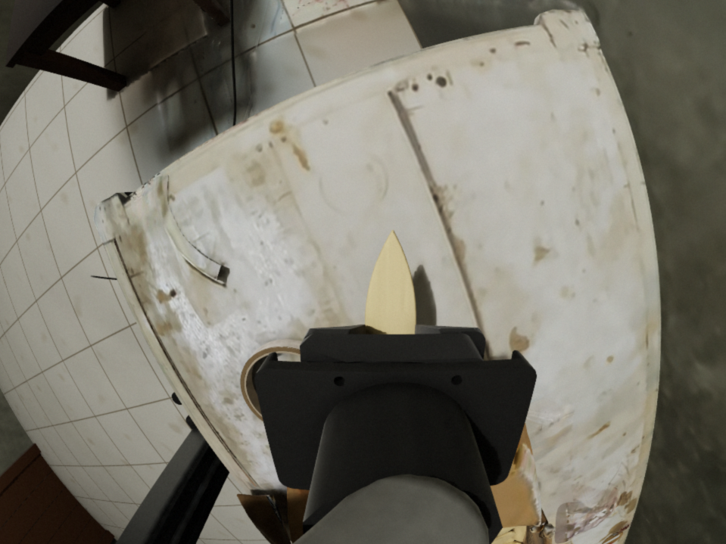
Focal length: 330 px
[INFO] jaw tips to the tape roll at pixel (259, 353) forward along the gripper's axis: 4.3 cm
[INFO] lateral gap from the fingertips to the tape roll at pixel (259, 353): Left 11.0 cm
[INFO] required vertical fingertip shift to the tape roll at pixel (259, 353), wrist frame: Down 4.1 cm
